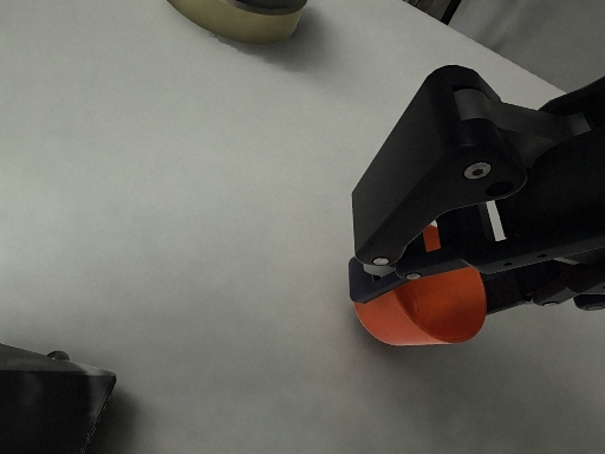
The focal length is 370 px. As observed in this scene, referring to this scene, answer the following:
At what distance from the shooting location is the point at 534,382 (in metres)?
0.234

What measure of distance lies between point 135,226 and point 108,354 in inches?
2.30

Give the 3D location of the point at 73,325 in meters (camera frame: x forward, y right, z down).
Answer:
(0.147, -0.092, 0.040)

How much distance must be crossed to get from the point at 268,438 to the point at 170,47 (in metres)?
0.232

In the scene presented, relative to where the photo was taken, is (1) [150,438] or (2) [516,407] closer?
(1) [150,438]

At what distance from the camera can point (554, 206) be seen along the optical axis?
0.094 meters

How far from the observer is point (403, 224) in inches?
3.85

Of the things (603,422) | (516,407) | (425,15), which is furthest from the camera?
(425,15)

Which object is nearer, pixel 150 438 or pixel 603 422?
pixel 150 438

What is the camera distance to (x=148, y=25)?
23.7 cm

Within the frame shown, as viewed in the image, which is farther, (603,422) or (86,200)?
(603,422)

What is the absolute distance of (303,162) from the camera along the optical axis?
0.238 metres

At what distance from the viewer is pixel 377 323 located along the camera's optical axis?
172mm

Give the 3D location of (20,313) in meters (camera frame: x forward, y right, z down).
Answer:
(0.142, -0.109, 0.034)

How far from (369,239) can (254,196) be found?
0.375ft

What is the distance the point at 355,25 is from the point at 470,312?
28.7 centimetres

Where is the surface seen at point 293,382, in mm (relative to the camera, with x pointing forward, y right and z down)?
(172, -4, 73)

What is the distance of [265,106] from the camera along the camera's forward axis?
247mm

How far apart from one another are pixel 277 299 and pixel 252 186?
68mm

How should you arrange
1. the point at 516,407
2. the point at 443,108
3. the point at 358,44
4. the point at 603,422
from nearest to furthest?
the point at 443,108 < the point at 516,407 < the point at 603,422 < the point at 358,44

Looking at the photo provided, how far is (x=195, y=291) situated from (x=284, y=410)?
68 millimetres

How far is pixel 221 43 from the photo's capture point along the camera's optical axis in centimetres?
25.8

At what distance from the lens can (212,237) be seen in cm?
18.9
